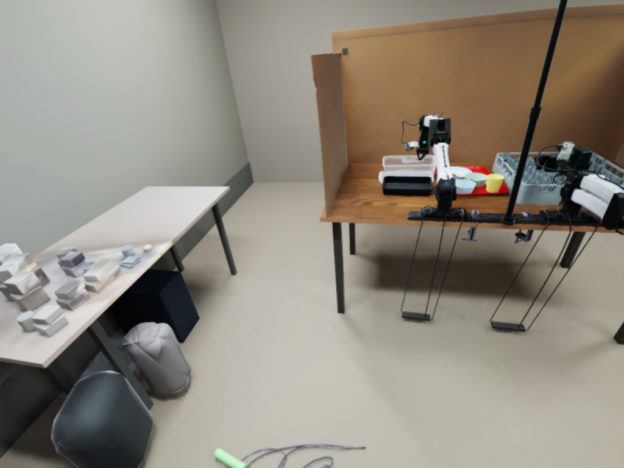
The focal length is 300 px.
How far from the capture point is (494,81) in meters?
1.738

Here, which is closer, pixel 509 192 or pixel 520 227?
pixel 520 227

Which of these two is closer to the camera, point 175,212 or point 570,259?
point 175,212

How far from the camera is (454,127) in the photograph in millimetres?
1911

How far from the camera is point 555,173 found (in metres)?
1.561

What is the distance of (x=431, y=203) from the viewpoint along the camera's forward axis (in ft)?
5.119

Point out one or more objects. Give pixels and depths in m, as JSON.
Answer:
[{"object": "grey sack", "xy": [163, 379], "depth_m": 1.475}, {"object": "black rectangular container", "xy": [390, 184], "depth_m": 1.809}]

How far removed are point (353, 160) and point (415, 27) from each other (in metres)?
0.847

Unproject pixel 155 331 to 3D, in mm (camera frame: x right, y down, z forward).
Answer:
(-734, 456, 1403)

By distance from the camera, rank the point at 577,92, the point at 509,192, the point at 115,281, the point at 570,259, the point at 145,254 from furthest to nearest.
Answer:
the point at 570,259 → the point at 577,92 → the point at 509,192 → the point at 145,254 → the point at 115,281

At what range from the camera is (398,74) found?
1834 mm

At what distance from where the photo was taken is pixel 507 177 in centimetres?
162.3

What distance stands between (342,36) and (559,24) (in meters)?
1.158

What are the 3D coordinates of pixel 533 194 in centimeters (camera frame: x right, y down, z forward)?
(106.2, -19.1, 143.2)

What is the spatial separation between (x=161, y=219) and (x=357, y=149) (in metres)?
1.366

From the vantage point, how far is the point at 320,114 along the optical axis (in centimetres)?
136.2

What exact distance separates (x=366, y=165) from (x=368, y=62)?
25.18 inches

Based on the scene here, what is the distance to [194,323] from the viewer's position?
200.1 centimetres
